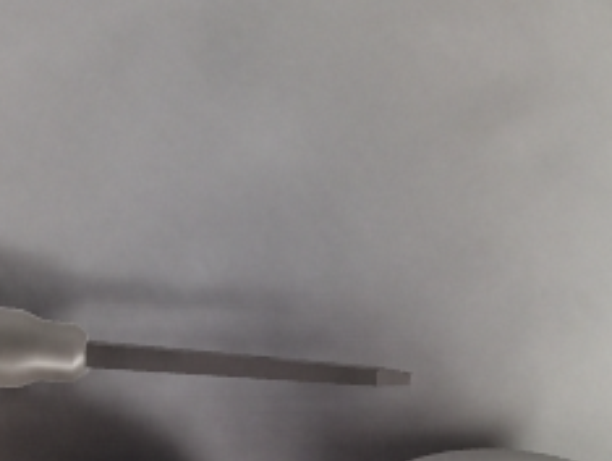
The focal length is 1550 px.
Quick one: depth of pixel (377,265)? Approx. 14.3 cm.
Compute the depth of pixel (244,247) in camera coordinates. Approx. 14.2 cm.
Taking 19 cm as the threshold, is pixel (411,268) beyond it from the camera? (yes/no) No.
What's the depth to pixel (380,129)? Approx. 14.0 cm.
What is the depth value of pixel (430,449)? Approx. 14.8 cm.
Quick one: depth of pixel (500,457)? Approx. 14.4 cm.
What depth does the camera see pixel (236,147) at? Approx. 14.0 cm.
